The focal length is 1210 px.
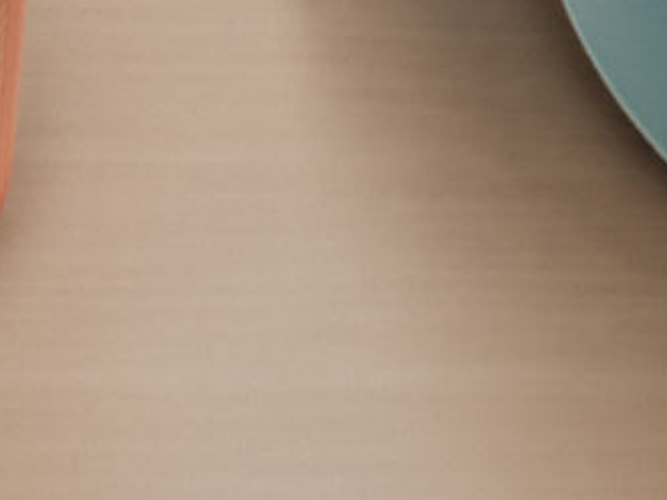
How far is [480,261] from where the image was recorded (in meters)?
0.217

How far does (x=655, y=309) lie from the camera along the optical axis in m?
0.221

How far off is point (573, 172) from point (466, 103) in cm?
2.4

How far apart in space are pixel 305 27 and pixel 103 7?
38mm

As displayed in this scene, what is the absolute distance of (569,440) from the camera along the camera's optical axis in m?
0.207

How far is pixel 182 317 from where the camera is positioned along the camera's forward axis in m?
0.201

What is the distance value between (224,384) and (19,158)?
0.174 feet

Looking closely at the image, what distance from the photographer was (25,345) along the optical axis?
0.194 meters

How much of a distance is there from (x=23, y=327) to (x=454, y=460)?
74 millimetres

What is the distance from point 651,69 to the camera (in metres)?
0.207

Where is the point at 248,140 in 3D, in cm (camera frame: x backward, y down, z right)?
(-21.7, -2.0, -1.5)

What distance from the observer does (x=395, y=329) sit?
20.8cm

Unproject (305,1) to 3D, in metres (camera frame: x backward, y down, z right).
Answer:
(-0.231, -0.048, -0.005)

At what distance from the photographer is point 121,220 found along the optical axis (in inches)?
8.09

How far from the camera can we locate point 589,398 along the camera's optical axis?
211 millimetres

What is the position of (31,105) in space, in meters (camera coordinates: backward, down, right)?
(-0.210, -0.025, -0.053)

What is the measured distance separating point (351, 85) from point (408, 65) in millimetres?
12
